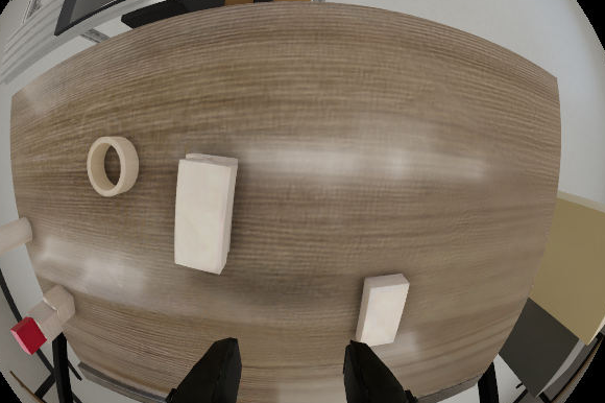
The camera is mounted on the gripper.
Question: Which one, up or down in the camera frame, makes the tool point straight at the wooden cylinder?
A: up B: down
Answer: A

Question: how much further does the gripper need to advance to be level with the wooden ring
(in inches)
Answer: 1.2 inches

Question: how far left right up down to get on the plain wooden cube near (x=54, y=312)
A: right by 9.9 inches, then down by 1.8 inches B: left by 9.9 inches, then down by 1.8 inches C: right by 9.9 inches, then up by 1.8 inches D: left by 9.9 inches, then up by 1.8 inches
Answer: B

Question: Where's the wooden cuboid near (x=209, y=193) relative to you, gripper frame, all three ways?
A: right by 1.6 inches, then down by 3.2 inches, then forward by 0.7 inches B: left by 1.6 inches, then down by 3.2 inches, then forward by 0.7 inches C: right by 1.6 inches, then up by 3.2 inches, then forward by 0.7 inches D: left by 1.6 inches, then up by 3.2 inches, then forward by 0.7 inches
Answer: D

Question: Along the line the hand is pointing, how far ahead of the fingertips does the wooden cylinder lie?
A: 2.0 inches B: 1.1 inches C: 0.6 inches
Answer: A

